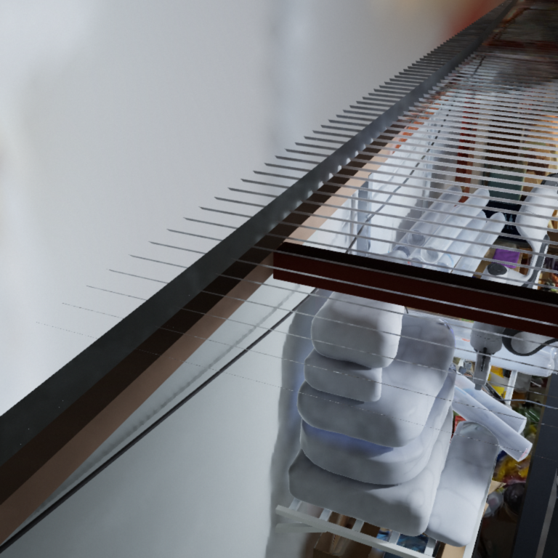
Ranking the point at [302, 269] and the point at [336, 525] by depth, the farther comes out as the point at [336, 525].
Out of the white bag at [474, 471] and the point at [265, 414], closest to the camera is the point at [265, 414].
Depth comparison of the point at [541, 480] and the point at [349, 461]: the farther is the point at [541, 480].
Straight-line distance, the point at [302, 269] to the white bag at [474, 471]: one hundred centimetres.
The point at [349, 461] and the point at [336, 525] sit about twenty centimetres from each other.
Depth-wise, of the point at [317, 543] and the point at [136, 422], the nearer is the point at [136, 422].
The distance of the point at [136, 422] from the point at [317, 543] is about one hundred thirty-six centimetres.
